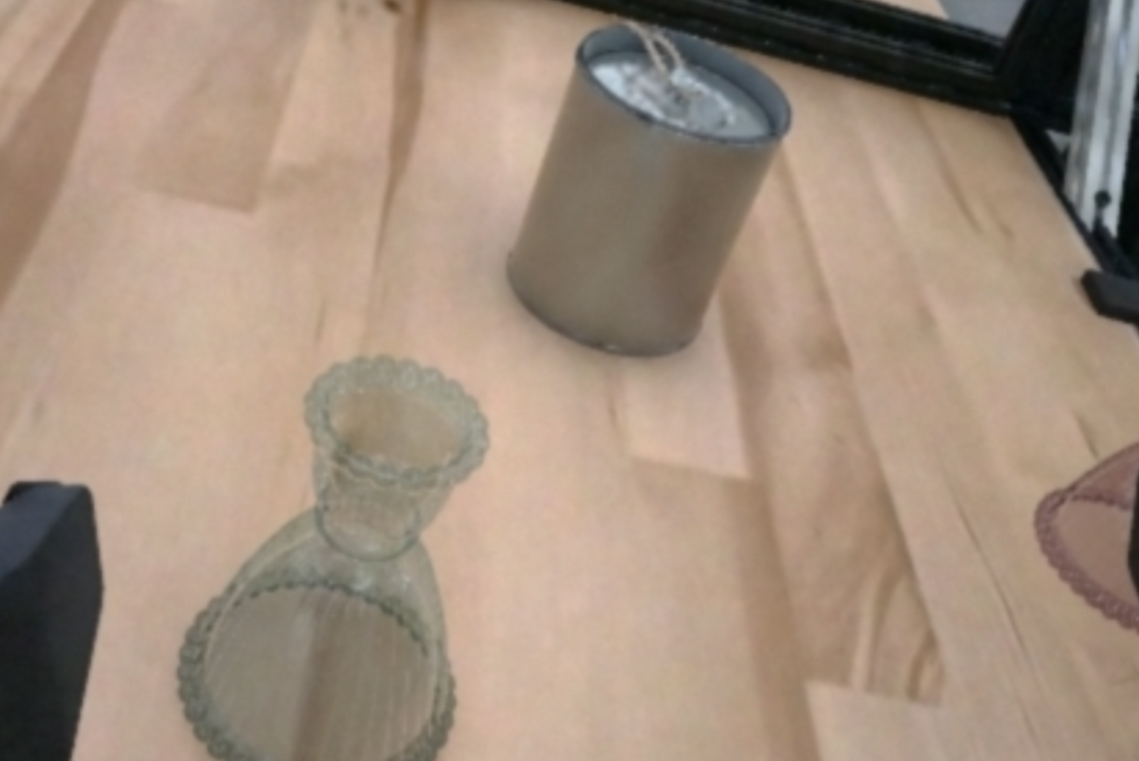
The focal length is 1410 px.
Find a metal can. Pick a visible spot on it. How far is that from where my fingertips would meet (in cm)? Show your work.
Where the fingertips would meet: at (616, 527), depth: about 11.1 cm
Metal can: at (631, 253), depth: about 47.2 cm
Ahead = object depth - fingertip depth = 47.2 - 11.1 = 36.1 cm
Right of the fingertips: about 4.2 cm
Down from the fingertips: about -2.5 cm
Total distance = sqrt(ahead^2 + right^2 + down^2) = sqrt(36.1^2 + 4.2^2 + (-2.5)^2) = 36.4 cm
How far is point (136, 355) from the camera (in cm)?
43.1
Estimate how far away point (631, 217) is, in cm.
46.6
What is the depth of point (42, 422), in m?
0.398
